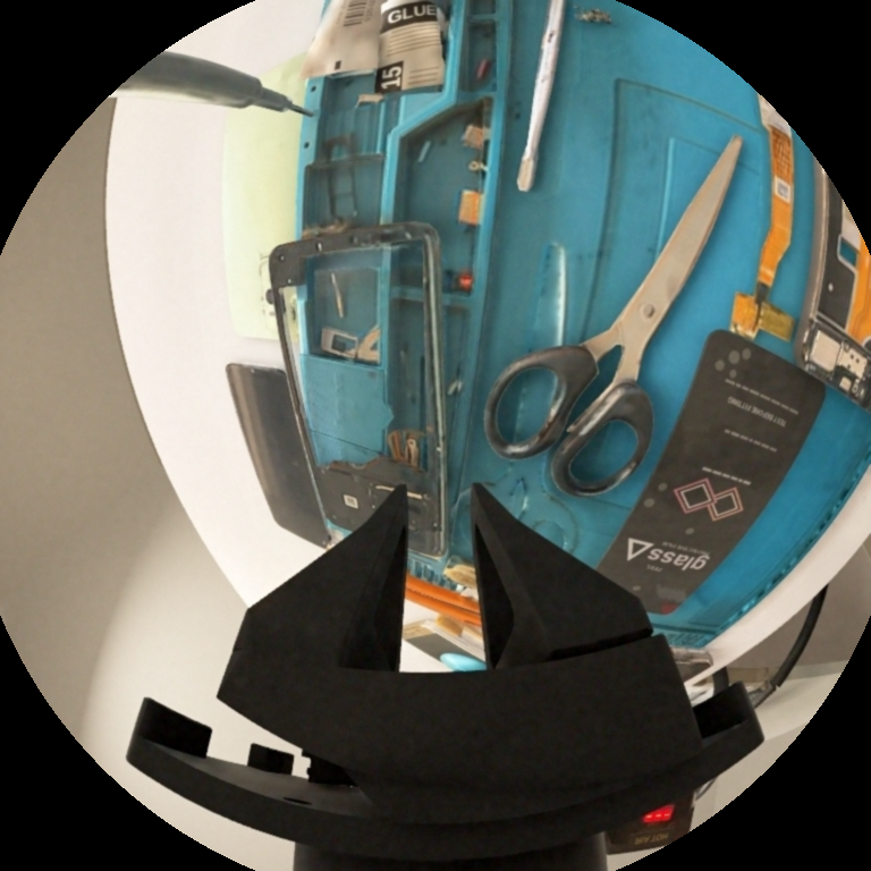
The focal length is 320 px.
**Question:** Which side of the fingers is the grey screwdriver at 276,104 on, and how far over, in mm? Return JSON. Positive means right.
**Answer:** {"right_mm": -58}

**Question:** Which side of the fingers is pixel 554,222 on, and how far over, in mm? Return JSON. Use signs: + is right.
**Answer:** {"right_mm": 38}

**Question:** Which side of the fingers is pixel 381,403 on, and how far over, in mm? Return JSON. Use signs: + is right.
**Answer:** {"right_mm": -24}

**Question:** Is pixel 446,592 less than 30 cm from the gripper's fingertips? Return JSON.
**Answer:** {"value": true}

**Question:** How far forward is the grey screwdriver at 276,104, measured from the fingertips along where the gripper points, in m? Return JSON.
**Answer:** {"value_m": 0.025}

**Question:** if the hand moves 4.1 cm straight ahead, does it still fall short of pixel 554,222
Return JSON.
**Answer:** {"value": false}

